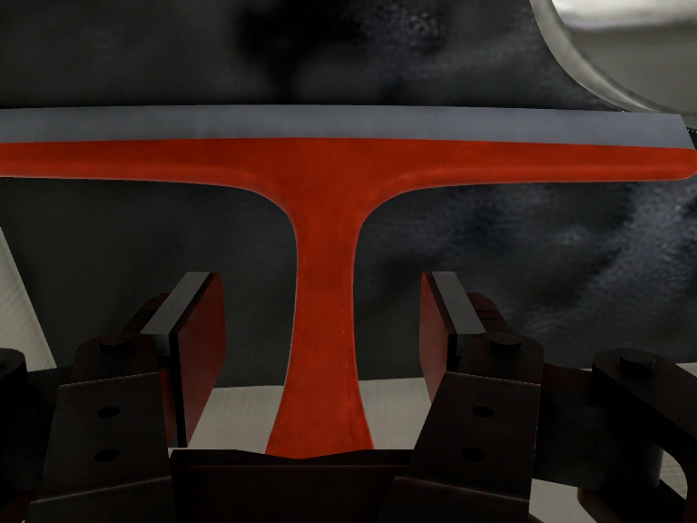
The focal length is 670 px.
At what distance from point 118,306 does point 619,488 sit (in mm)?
220

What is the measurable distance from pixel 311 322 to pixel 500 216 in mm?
110

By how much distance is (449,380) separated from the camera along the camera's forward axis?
84 millimetres

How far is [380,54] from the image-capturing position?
0.739 feet

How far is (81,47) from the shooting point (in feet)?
0.736

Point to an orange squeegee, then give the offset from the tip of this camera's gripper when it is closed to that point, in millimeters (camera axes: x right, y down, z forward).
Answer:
[273,144], offset (-18, -51, 68)

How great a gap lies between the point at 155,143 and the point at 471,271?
0.421 feet

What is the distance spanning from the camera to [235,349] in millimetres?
283

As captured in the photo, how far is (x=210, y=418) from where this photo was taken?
0.277m

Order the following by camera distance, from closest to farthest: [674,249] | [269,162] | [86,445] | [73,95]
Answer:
[86,445] < [269,162] < [73,95] < [674,249]

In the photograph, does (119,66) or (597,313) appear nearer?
(119,66)

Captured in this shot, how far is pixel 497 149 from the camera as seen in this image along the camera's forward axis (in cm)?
21.5

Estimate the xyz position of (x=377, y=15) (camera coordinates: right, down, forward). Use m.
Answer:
(0.010, -0.080, 0.219)

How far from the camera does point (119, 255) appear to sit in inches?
10.32

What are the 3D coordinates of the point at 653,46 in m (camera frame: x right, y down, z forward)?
(0.176, -0.124, 0.386)

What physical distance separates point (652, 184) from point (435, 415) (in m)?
0.205

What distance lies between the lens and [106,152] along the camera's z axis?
8.43 inches

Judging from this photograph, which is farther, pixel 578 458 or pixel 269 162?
pixel 269 162
